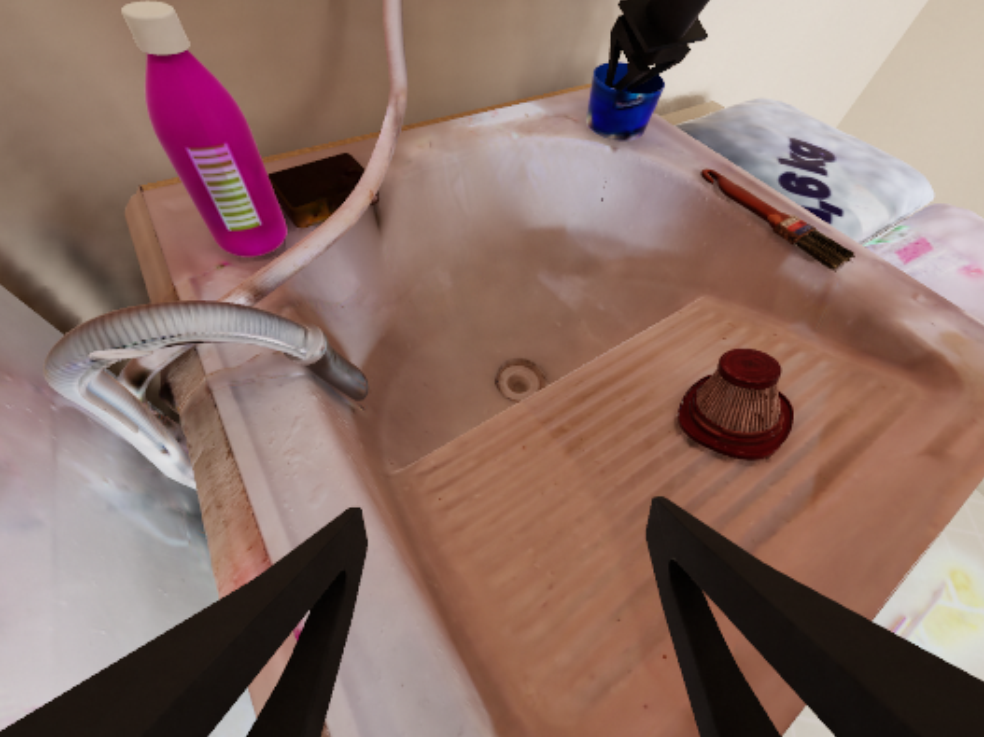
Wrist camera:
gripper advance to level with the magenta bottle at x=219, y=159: 10.7 inches
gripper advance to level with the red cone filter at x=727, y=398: 9.2 inches
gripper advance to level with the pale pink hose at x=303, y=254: 10.5 inches
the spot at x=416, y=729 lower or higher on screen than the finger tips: lower
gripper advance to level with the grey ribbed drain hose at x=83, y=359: 4.9 inches
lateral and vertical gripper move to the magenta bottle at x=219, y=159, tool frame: left 8.5 inches, up 3.7 inches
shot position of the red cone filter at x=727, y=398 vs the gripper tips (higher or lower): higher
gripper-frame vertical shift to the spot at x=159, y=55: up 6.1 inches
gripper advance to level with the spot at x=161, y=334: 5.5 inches
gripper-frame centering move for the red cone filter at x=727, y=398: right 7.7 inches, down 3.7 inches
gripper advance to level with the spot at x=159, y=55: 10.0 inches
